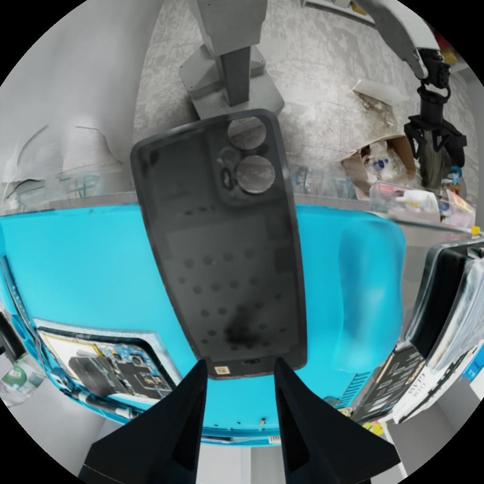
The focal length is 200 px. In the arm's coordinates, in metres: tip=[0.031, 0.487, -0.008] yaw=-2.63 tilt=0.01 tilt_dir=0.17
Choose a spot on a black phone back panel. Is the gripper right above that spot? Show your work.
Black phone back panel: pixel (256, 301)
Spot straight below the gripper: (241, 341)
Error right in the image: about 0.008 m
Error up in the image: about 0.031 m
Image right, in the arm's axes = (cos(yaw), sin(yaw)) = (cos(-2.63), sin(-2.63)) = (-0.872, -0.490)
Image up, in the arm's axes = (-sin(yaw), cos(yaw)) = (0.490, -0.872)
Move = error right * image right + error up * image up = 0.008 * (-0.872, -0.490) + 0.031 * (0.490, -0.872) = (0.008, -0.031) m
Target = tip + move = (0.031, 0.487) + (0.008, -0.031) = (0.039, 0.456) m
Length of the move = sqrt(0.008^2 + (-0.031)^2) = 0.032 m
Lined up (within 0.02 m)? 0.032 >= 0.02, so no
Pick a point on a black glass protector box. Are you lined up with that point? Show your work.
Black glass protector box: pixel (389, 383)
Spot straight below the gripper: (241, 341)
Error right in the image: about 0.158 m
Error up in the image: about -0.091 m
Image right, in the arm's axes = (cos(yaw), sin(yaw)) = (cos(-2.63), sin(-2.63)) = (-0.872, -0.490)
Image up, in the arm's axes = (-sin(yaw), cos(yaw)) = (0.490, -0.872)
Move = error right * image right + error up * image up = 0.158 * (-0.872, -0.490) + (-0.091) * (0.490, -0.872) = (-0.182, 0.002) m
Target = tip + move = (0.031, 0.487) + (-0.182, 0.002) = (-0.151, 0.489) m
Length of the move = sqrt((-0.182)^2 + 0.002^2) = 0.182 m
Lined up (within 0.02 m)? 0.182 >= 0.02, so no
